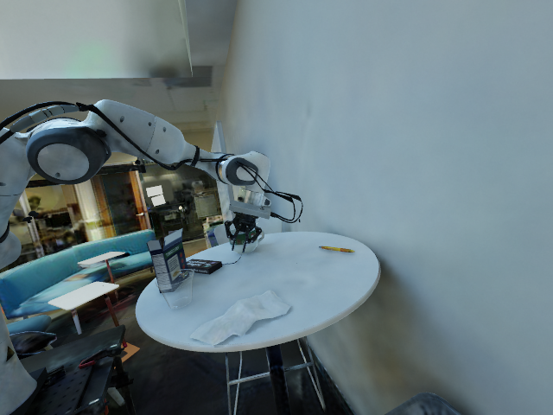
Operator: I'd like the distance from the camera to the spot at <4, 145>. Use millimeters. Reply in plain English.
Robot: 396 millimetres from the camera.
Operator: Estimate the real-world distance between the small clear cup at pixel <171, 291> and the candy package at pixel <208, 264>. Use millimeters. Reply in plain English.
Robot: About 238 millimetres apart.
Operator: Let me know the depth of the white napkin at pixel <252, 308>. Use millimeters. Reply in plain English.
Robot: 473 millimetres from the camera.
